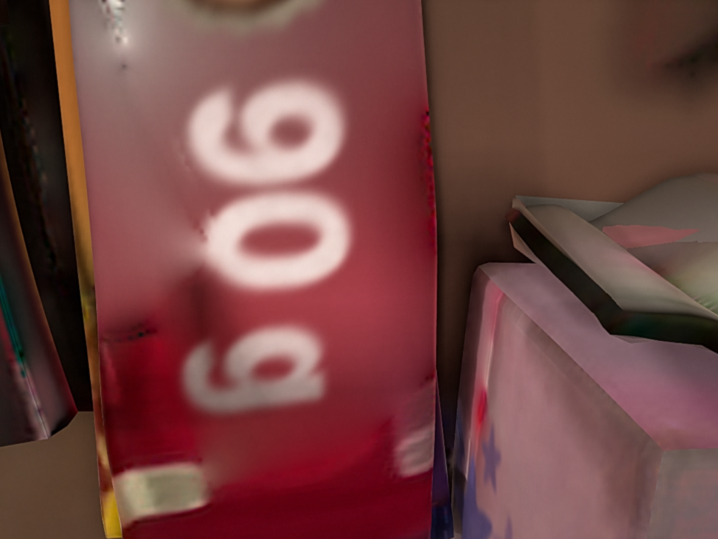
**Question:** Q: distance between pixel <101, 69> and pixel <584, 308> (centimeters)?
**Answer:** 10.7cm

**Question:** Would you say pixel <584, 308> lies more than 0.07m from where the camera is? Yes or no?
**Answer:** yes

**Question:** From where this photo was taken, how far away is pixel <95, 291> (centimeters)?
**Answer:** 16.0cm

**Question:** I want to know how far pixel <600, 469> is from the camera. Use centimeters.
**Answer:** 12.2cm

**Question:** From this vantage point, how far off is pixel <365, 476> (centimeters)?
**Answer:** 18.3cm

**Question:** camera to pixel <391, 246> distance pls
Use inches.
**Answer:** 6.7in

